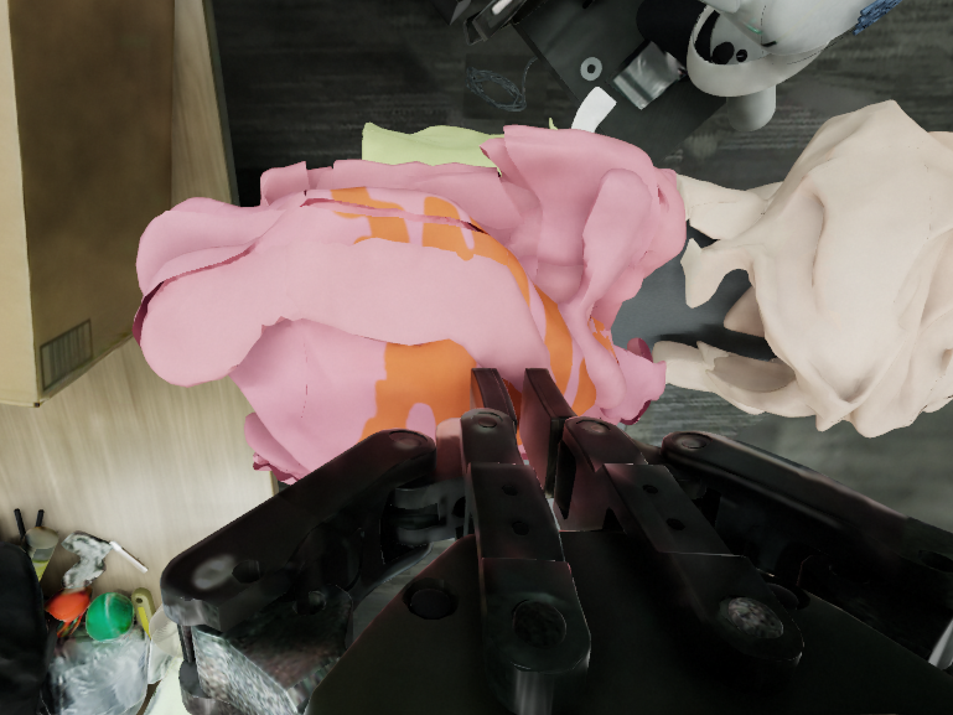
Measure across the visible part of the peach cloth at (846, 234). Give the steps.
Physical size ~ 16.0 cm
Endpoints: (819, 431), (865, 106)
Size in the image = sqrt((865 - 819)**2 + (431 - 106)**2) = 328 px
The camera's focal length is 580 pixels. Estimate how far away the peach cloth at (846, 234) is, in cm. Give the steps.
Depth = focal length * physical size / size in the image = 580 * 16.0 / 328 = 28.3 cm
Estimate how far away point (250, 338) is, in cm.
17.4
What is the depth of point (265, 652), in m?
0.080
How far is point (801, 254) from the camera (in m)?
0.281
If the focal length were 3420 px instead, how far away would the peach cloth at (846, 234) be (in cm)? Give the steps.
Depth = focal length * physical size / size in the image = 3420 * 16.0 / 328 = 166.8 cm
